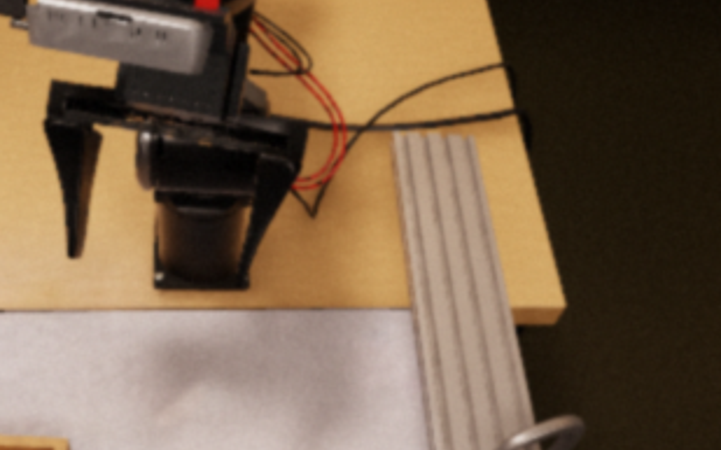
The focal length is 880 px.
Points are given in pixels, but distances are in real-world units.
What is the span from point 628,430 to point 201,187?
3.865 feet

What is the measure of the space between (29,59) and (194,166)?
13.90 inches

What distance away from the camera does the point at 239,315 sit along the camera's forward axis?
0.713 meters

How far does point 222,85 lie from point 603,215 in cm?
156.8

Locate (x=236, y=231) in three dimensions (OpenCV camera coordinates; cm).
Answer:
(-9.7, 0.5, 68.8)

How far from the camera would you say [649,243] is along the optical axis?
188.0 centimetres

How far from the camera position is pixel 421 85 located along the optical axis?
3.089 feet

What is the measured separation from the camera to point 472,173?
2.768 ft

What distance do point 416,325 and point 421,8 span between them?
1.443 ft

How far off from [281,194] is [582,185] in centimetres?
156.8

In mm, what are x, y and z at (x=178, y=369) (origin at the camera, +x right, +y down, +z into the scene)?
(-142, 112, 672)

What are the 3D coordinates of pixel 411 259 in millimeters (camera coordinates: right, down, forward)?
(43, 30, 758)

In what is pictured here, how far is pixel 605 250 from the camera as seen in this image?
6.058ft

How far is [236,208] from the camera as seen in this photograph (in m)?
0.663

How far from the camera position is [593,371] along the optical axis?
5.409 ft

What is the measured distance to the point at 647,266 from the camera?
6.027 ft

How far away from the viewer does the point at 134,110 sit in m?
0.480

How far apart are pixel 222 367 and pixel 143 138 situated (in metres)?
0.190
